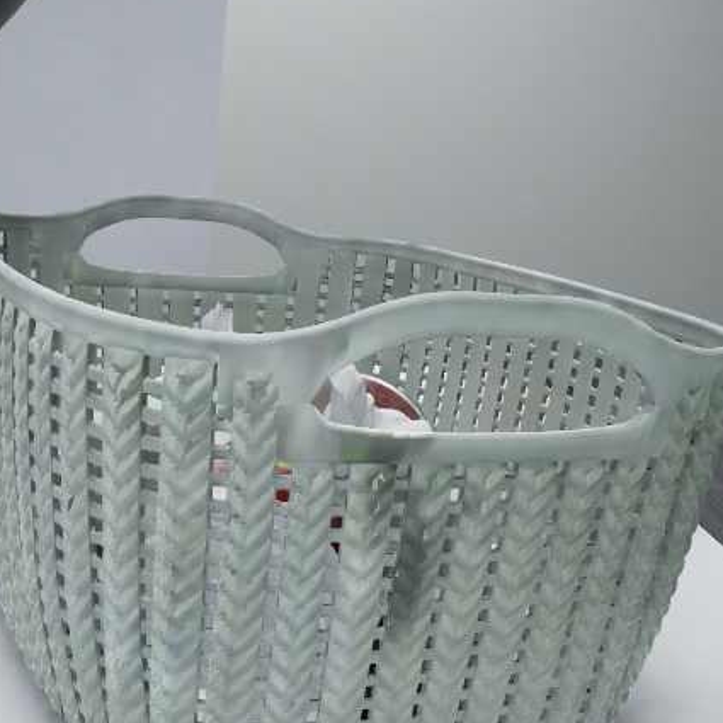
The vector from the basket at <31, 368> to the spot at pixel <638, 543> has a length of 0.12 m.
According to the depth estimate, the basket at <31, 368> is 0.22 m from the camera.
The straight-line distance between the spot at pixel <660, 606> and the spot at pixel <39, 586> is 0.13 m.
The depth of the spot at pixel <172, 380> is 0.20 m.
